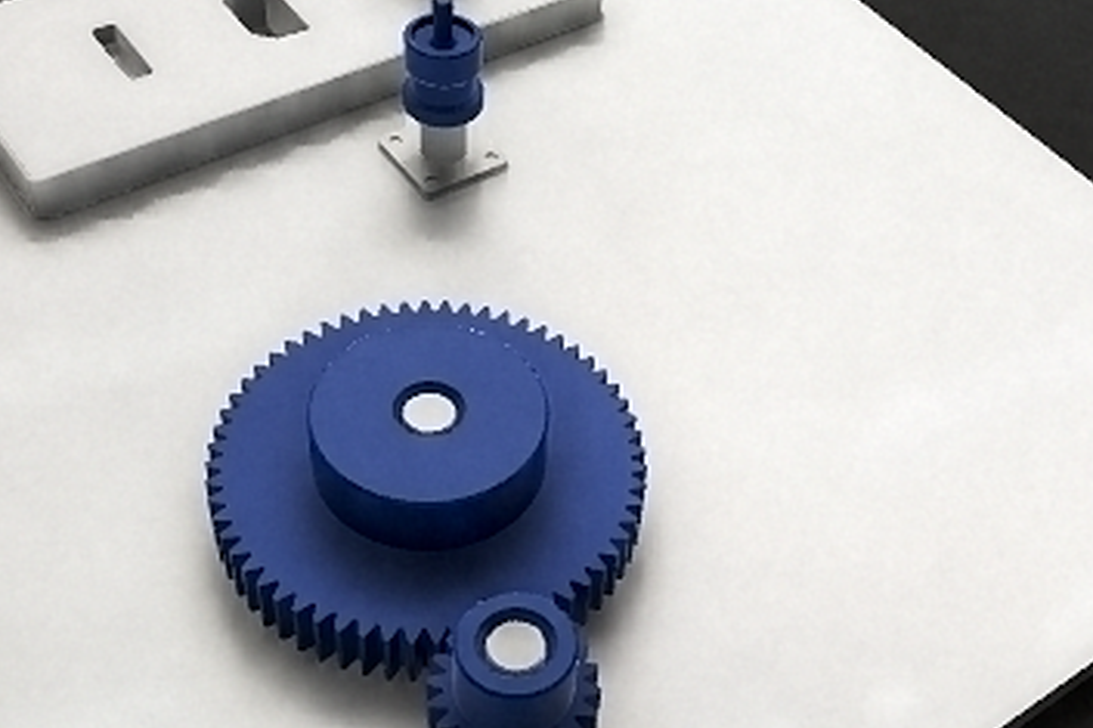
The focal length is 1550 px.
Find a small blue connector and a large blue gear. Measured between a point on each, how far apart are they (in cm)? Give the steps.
Small blue connector: pixel (425, 48), depth ≈ 26.0 cm
Large blue gear: pixel (422, 543), depth ≈ 21.0 cm
Difference in the image plane ≈ 7.9 cm
Depth difference = 26.0 − 21.0 = 5.0 cm
Total distance = √(difference in the image plane² + depth difference²) = √(7.9² + 5.0²) = 9.3 cm
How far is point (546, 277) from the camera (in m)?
0.263
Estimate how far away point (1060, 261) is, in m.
0.278
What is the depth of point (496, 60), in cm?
30.0
